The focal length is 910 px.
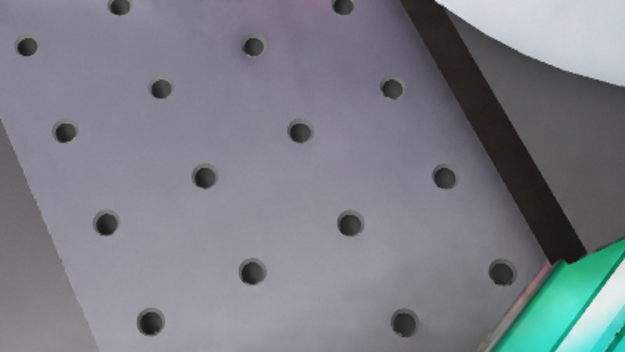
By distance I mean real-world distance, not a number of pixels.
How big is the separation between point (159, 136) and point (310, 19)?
4.8cm

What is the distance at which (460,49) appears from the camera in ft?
0.62

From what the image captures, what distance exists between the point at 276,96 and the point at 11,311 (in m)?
0.08

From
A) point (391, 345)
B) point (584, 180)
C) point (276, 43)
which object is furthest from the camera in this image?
point (276, 43)

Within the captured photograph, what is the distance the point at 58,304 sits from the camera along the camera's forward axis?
214 mm

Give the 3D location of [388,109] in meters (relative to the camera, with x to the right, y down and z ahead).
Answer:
(0.018, -0.016, 0.221)

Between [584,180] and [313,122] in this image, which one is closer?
[584,180]

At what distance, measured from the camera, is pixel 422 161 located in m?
0.22

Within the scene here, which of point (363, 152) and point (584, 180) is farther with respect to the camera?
point (363, 152)

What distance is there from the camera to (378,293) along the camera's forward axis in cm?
20.8

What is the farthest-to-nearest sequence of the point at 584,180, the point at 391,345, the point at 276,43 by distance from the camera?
the point at 276,43 > the point at 391,345 > the point at 584,180

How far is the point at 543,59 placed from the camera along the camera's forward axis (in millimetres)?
187

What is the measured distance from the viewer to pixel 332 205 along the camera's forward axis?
213mm

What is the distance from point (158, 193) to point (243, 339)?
39 mm

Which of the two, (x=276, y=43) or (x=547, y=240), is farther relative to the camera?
(x=276, y=43)

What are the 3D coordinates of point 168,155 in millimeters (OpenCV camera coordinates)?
(-34, -5, 214)

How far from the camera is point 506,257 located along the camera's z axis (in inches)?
8.36

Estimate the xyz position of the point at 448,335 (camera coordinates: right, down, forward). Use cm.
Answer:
(3.0, 3.5, 20.6)

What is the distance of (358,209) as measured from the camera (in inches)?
8.39

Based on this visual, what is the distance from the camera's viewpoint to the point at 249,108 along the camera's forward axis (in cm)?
21.9

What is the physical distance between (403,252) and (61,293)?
81mm
